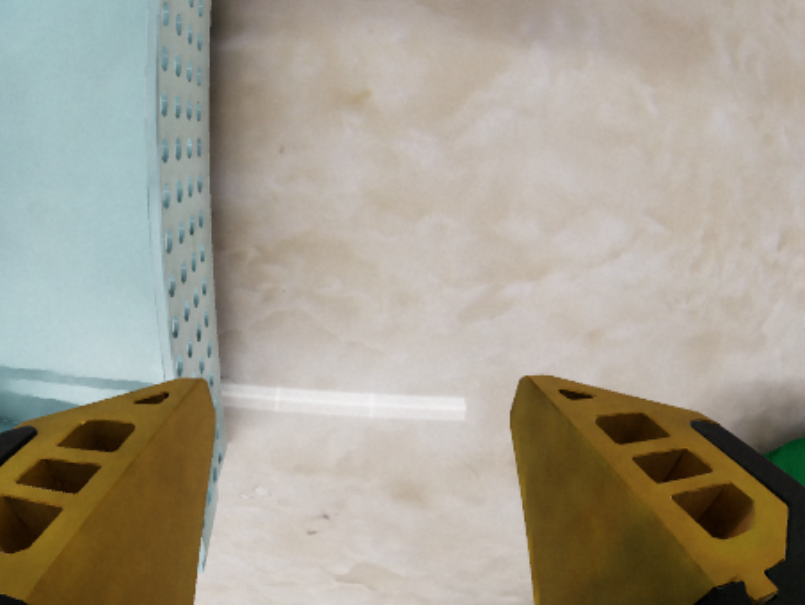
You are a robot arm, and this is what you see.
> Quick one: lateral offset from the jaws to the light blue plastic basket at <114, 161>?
114 mm left
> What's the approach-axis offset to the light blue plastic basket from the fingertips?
about 142 mm
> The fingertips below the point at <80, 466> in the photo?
no
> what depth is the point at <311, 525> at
about 276 mm
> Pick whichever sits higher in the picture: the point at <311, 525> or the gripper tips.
the gripper tips
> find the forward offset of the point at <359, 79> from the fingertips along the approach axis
about 153 mm
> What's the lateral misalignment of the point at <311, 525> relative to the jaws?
21 mm left
